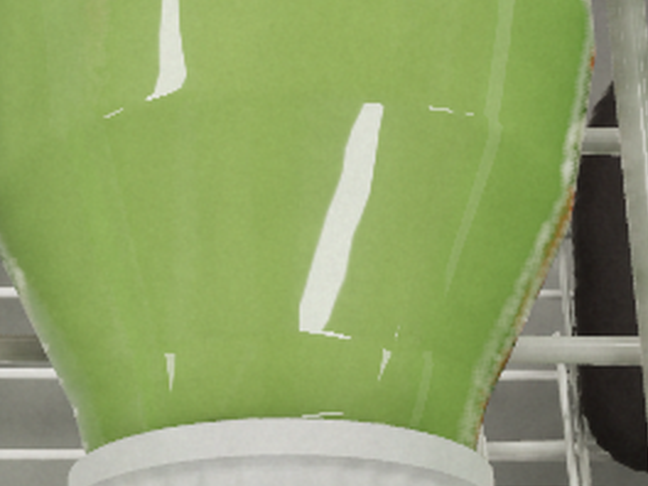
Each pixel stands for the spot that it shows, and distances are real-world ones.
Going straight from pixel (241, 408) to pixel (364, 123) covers 2.1 cm.
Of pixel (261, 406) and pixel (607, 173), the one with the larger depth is pixel (607, 173).
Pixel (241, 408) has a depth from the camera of 10.8 cm.
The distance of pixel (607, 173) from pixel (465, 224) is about 32.0 cm.
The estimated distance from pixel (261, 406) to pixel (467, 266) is 1.8 cm.
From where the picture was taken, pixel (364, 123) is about 10.9 cm away.
